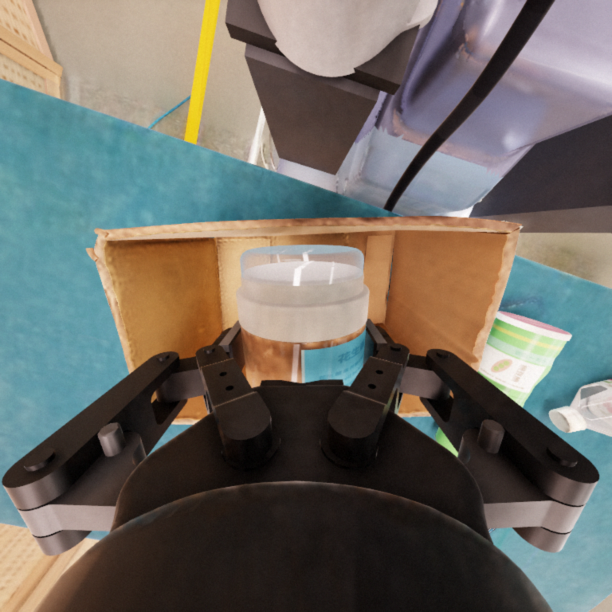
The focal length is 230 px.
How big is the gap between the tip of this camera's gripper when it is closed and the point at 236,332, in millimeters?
45

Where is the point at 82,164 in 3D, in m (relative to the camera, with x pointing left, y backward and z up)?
(0.246, -0.255, 0.156)

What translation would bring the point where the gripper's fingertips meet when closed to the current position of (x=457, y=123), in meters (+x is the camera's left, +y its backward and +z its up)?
(-0.115, -0.021, 0.155)

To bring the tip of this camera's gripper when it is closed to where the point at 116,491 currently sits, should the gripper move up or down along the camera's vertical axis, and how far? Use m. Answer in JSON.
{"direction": "down", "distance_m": 0.028}

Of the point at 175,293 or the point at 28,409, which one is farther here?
the point at 28,409

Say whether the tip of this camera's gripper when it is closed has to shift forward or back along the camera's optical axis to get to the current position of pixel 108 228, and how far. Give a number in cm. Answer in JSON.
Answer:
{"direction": "forward", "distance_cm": 12.2}

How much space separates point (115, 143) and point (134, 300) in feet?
0.708

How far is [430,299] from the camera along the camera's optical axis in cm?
20.8

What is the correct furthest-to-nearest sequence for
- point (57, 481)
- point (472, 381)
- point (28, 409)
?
point (28, 409) → point (472, 381) → point (57, 481)

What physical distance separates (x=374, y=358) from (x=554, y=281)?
367mm

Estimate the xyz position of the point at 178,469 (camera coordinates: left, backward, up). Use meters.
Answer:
(0.030, -0.055, -0.039)

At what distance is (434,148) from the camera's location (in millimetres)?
201

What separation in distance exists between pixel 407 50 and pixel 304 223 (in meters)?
0.232

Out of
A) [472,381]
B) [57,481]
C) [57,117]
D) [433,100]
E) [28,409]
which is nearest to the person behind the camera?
[57,481]

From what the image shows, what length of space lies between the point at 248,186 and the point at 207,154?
5.2cm

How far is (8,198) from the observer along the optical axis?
264 mm

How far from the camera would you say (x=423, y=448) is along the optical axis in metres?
0.059

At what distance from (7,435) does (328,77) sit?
26.73 inches

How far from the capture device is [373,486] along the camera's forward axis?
0.166 ft

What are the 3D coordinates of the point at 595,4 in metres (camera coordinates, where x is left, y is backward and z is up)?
(-0.245, -0.196, 0.255)

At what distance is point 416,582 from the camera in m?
0.020

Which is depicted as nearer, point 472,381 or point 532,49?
point 472,381

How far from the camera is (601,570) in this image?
0.495m

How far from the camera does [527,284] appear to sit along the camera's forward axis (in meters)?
0.301

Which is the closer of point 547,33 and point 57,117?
point 547,33

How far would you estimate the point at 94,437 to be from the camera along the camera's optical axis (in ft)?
0.207

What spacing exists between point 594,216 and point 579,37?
0.959 ft
